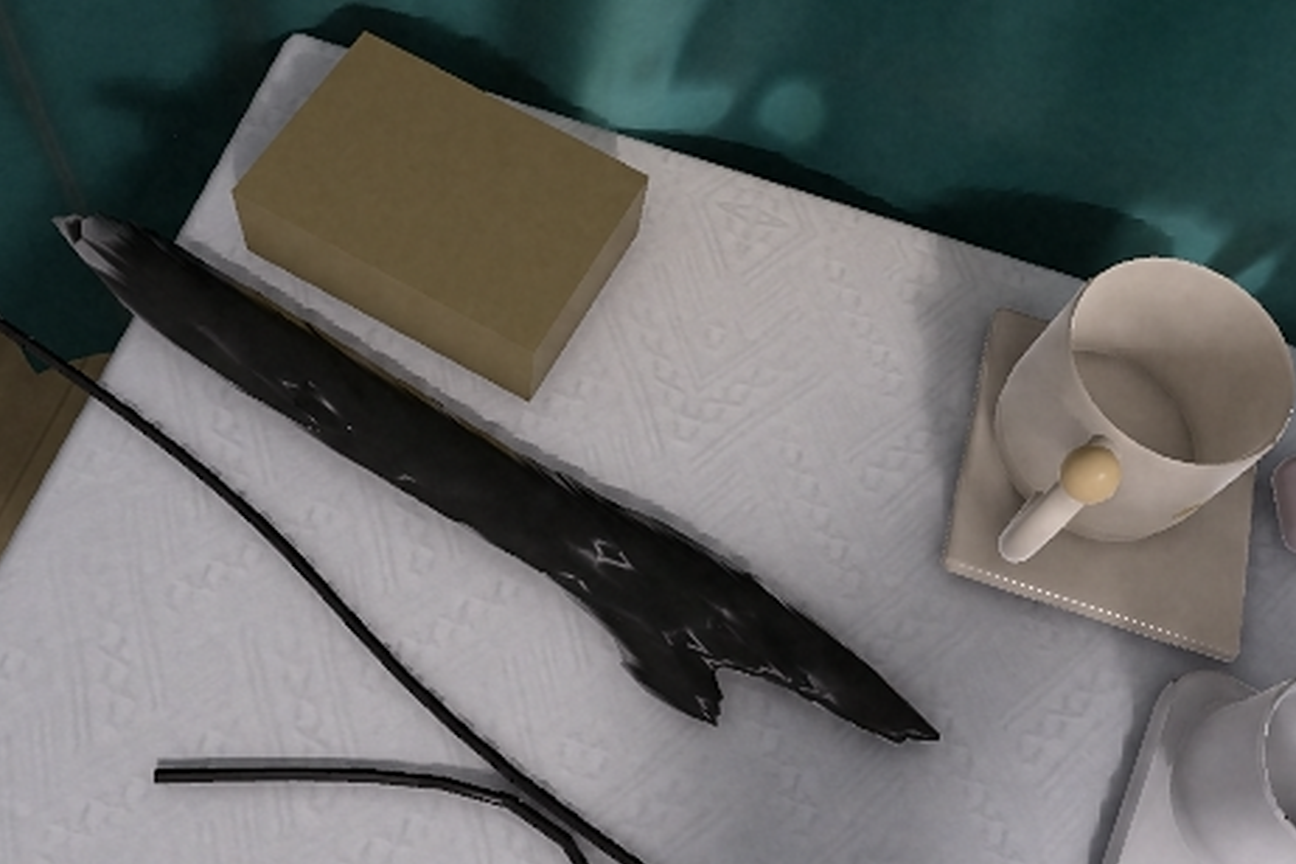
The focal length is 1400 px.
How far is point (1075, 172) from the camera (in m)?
0.67
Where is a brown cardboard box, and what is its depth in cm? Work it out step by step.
Location: (534, 242)
Endpoints: (286, 125), (597, 294)
Size in pixels = √((597 − 286)² + (294 − 125)²) = 354 px
Real size ≈ 16.7 cm
Depth = focal length × real size / size in pixels = 1400 × 16.7 / 354 = 66.0 cm
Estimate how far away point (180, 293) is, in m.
0.65
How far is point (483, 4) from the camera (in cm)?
77.7
